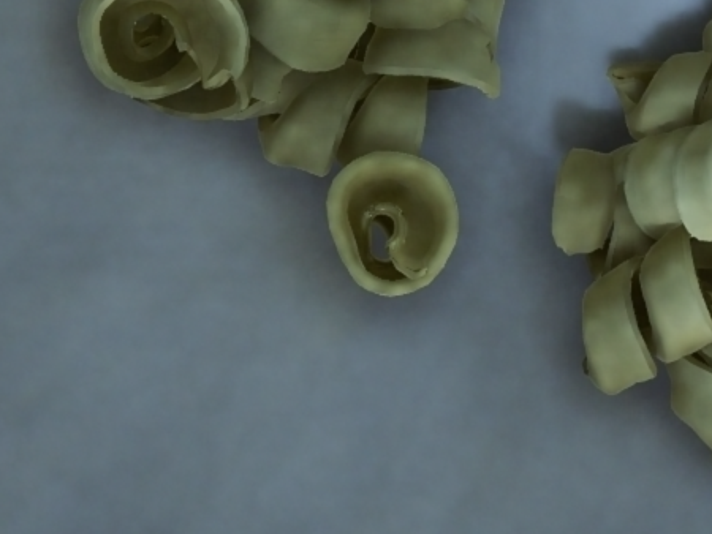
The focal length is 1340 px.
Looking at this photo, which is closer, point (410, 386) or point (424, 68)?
point (424, 68)

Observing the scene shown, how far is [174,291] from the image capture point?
198 millimetres

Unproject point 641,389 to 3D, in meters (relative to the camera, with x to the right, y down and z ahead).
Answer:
(0.046, 0.020, 0.213)

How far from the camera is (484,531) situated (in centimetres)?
20.1

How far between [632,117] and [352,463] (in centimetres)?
6.9

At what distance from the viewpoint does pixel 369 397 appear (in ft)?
0.679

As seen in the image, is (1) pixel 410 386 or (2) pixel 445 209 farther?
(1) pixel 410 386

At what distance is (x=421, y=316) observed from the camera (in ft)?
0.703

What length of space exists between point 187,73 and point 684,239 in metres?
0.076

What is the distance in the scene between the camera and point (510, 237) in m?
0.222

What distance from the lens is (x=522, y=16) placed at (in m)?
0.213

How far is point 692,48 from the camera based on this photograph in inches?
8.19

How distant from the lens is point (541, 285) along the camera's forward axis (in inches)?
8.66

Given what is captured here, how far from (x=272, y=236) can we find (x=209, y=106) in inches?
0.93

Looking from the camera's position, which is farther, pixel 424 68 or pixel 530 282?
pixel 530 282

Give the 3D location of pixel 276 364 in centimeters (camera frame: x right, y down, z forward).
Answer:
(-1.2, 1.5, 20.3)

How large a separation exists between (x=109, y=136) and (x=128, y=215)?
0.46 inches

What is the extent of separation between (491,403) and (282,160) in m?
0.051

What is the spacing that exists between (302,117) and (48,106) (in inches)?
1.39

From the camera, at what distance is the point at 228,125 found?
20.7cm

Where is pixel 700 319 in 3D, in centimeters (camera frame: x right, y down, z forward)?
(5.1, 0.8, 19.4)
